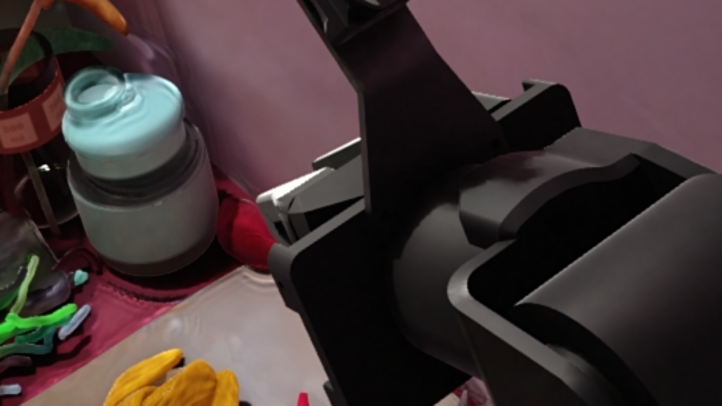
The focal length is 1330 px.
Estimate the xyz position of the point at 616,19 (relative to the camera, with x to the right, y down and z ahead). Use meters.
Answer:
(0.081, -0.058, 0.429)

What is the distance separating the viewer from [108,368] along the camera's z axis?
717mm

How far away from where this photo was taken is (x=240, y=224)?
2.476ft

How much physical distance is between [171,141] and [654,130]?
33.4 cm

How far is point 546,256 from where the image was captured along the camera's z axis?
33.1 centimetres

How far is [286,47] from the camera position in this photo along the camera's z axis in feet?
2.109

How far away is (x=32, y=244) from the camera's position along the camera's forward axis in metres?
0.772

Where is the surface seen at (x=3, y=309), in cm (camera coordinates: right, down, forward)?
(-20.2, 6.1, 74.0)

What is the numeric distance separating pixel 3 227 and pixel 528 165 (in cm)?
51.1

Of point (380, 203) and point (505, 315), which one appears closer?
point (505, 315)

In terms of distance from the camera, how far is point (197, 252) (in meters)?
0.762

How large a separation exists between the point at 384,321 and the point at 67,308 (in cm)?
38.6

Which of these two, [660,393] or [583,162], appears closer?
[660,393]

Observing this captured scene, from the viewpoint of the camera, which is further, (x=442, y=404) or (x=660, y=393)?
(x=442, y=404)

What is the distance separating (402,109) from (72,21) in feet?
1.960

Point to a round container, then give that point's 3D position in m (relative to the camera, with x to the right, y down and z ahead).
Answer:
(182,206), at (-0.098, 0.002, 0.730)

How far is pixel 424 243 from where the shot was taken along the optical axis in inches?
13.97

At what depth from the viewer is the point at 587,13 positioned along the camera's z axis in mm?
440
